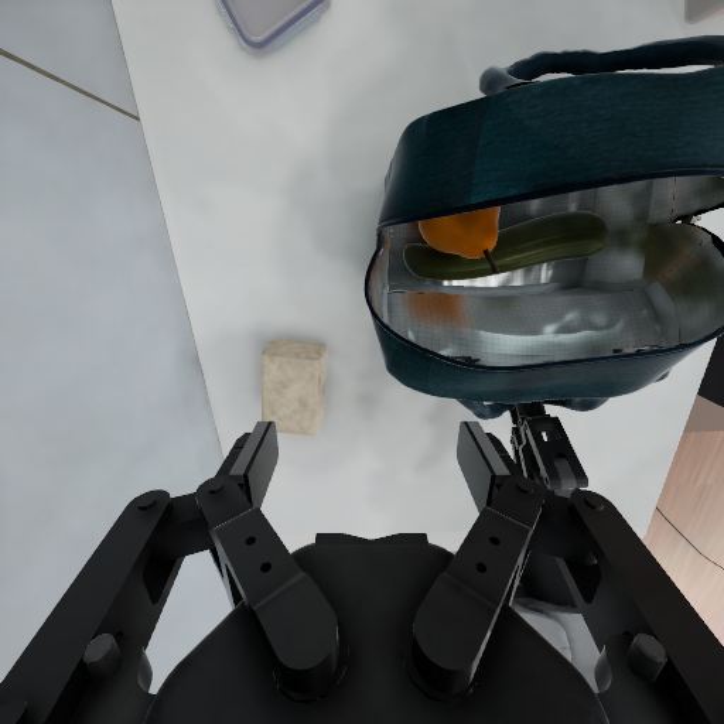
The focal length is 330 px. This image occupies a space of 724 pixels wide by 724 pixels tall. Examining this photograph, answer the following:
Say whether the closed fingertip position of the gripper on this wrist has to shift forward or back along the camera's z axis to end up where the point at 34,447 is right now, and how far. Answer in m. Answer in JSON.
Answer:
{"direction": "forward", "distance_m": 0.045}

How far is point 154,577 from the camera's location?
0.320 ft

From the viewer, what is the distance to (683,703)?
2.36 inches

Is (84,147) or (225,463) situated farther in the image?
(84,147)

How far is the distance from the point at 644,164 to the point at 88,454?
1.202 feet

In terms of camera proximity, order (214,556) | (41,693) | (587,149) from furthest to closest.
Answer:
(587,149), (214,556), (41,693)

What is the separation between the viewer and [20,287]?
0.196 m

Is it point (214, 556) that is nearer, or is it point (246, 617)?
point (246, 617)

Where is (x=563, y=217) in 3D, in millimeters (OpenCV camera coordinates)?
(179, -129, 290)

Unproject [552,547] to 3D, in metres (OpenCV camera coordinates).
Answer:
(0.060, 0.059, 0.103)

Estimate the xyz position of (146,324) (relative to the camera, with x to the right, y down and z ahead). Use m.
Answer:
(-0.201, -0.035, 0.304)

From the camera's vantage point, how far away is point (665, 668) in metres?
0.064

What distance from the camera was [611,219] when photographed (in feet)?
1.004

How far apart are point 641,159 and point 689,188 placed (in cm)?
15.7

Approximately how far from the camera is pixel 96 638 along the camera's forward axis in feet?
0.217

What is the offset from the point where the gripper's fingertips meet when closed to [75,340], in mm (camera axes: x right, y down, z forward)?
(-205, -49, 75)

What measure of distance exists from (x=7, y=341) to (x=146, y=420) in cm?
12.9

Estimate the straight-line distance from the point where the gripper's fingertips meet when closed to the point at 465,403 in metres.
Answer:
0.107

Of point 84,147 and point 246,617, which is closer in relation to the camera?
point 246,617

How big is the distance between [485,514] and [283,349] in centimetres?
28.0

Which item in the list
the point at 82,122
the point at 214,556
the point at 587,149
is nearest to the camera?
the point at 214,556

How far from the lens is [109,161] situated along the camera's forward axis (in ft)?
0.877

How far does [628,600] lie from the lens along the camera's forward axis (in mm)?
75

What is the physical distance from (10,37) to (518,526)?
0.363m

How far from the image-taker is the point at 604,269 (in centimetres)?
31.8

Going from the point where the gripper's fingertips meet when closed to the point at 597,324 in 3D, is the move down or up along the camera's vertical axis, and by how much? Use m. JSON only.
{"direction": "up", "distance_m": 0.062}

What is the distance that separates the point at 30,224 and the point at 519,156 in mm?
285
